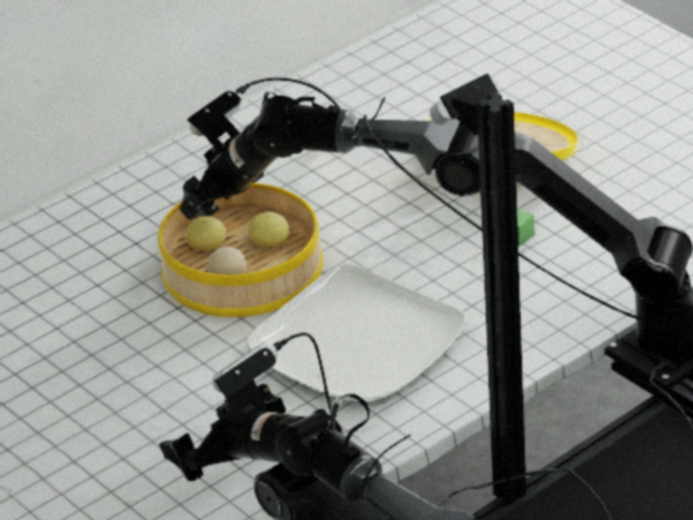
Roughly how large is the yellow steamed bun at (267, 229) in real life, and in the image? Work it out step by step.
Real size ≈ 5.7 cm
Edges: (247, 229), (289, 229)
Size in the image = 289 - 247 = 42 px
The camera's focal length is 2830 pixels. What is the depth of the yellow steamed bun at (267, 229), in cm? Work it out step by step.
Depth = focal length · real size / size in the image = 2830 · 5.7 / 42 = 384.1 cm
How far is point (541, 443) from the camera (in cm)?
469.5
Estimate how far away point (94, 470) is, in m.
3.543
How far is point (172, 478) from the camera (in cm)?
352.4
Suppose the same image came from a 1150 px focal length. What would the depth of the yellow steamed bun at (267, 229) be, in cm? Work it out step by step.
Depth = focal length · real size / size in the image = 1150 · 5.7 / 42 = 156.1 cm
